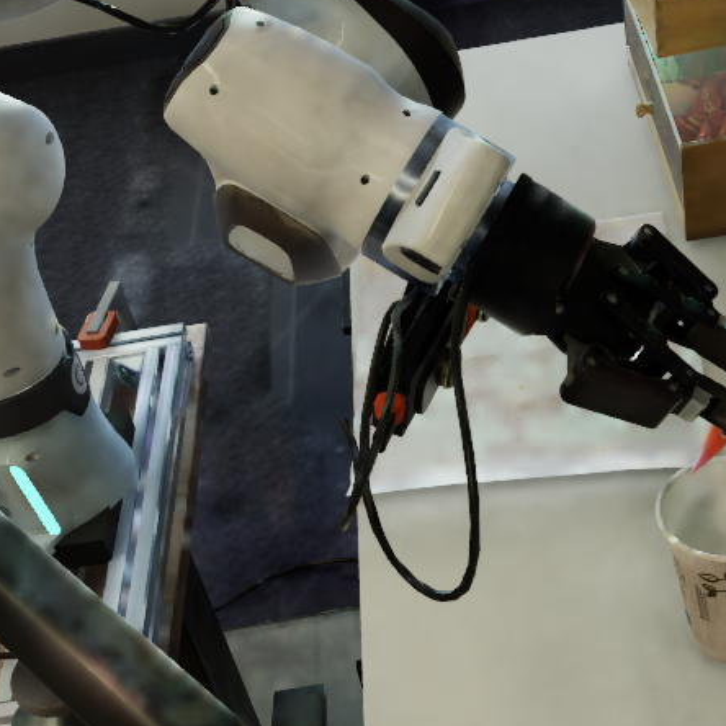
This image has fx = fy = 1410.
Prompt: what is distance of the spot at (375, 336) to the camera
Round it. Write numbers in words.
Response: One hundred twenty-two centimetres.

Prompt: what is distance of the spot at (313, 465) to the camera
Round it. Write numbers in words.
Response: Two hundred forty-five centimetres.

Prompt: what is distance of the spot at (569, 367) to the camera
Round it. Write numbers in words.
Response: Seventy-three centimetres.

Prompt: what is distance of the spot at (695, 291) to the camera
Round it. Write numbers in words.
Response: Seventy-nine centimetres.

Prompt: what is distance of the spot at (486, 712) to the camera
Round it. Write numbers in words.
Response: Eighty-nine centimetres.

